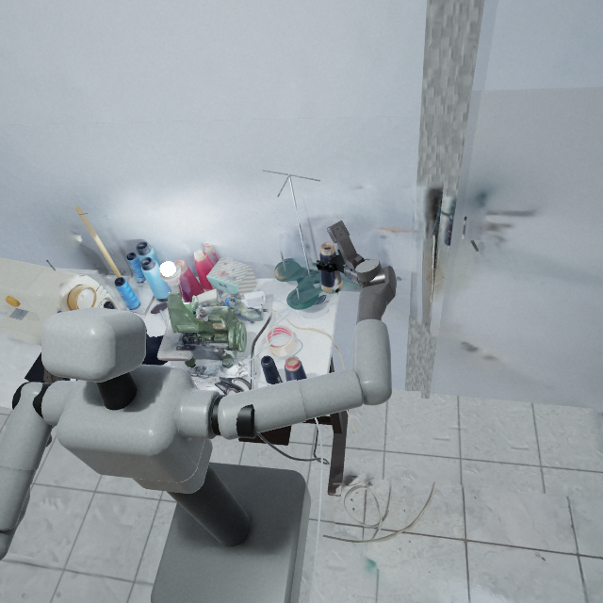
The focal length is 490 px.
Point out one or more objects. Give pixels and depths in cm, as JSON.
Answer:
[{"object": "green thread stand", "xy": [288, 269], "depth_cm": 169.3}, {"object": "lit white bulb lamp", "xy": [171, 269], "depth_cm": 157.7}, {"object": "green overlock machine", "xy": [227, 338], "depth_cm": 150.3}]

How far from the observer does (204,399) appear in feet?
3.305

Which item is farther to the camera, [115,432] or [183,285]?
[183,285]

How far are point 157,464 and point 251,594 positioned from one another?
906 mm

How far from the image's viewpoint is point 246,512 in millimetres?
1795

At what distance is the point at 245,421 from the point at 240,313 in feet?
2.421

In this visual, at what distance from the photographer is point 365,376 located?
40.55 inches

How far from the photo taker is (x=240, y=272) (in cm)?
171.5

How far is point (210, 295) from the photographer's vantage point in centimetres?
169.7

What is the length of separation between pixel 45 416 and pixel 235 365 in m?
0.614

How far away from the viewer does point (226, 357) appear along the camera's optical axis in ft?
5.172

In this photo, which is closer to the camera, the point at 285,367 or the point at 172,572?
the point at 285,367

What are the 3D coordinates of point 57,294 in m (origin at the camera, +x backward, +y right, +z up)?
(-1.497, -0.740, 0.021)

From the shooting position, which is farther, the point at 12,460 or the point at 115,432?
the point at 12,460

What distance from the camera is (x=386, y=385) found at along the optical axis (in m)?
1.024

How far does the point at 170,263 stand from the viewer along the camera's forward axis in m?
1.589

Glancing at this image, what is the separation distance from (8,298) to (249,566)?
1.182 metres

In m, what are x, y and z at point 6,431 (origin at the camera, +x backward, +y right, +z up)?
(-1.070, -0.638, -0.282)
